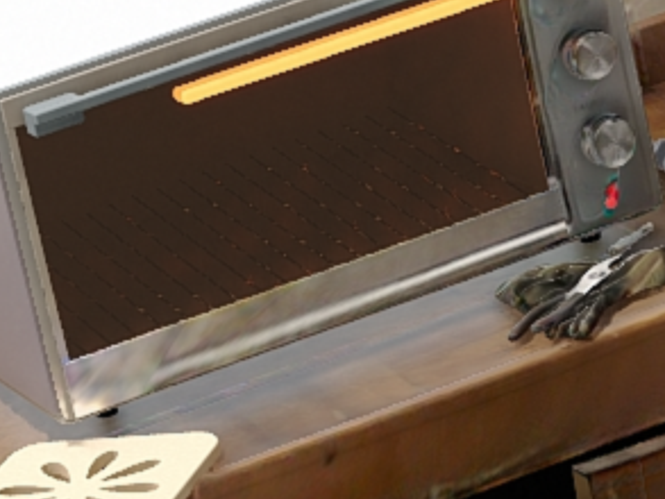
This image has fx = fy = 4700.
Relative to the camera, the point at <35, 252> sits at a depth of 3.7 m.
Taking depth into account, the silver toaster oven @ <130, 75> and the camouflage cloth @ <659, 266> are 0.5 m apart.
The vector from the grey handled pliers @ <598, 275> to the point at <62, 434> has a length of 0.5 m.
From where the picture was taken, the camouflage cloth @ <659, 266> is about 3.8 m away.
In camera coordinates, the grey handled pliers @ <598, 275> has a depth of 3.8 m.
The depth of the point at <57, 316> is 3.7 m.
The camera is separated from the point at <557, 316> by 3.7 m.
